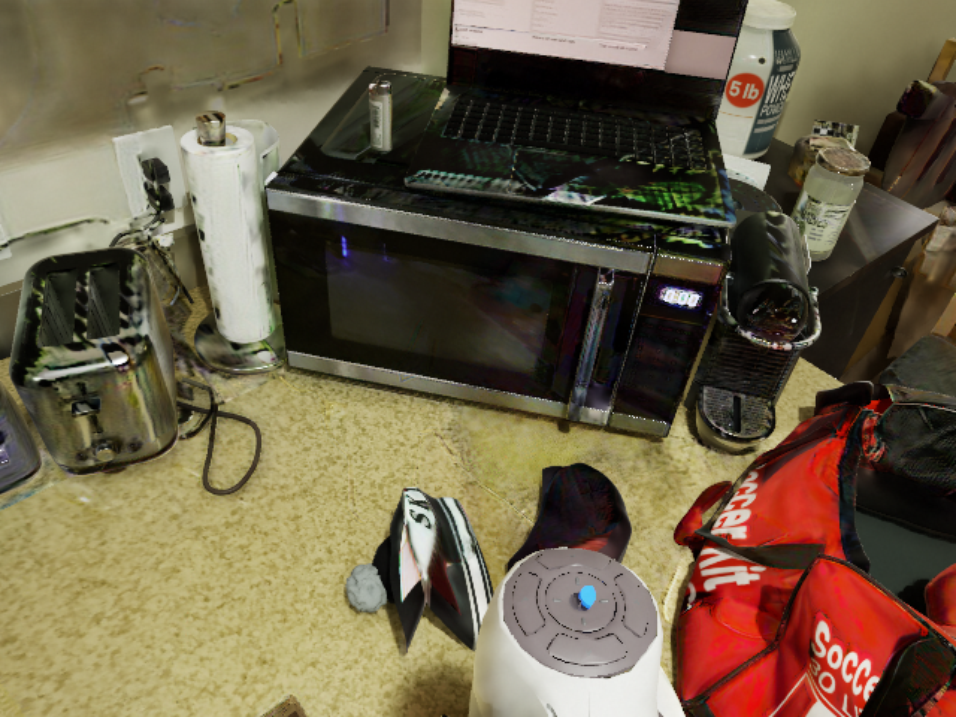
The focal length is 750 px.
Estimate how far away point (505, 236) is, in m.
0.802
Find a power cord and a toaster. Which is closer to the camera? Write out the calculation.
Power cord: at (209, 456), depth: about 89.9 cm
Toaster: at (88, 345), depth: about 79.8 cm
Depths: 79.8 < 89.9
Closer to the camera: toaster
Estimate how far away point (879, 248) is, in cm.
140.4
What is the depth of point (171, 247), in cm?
107.5
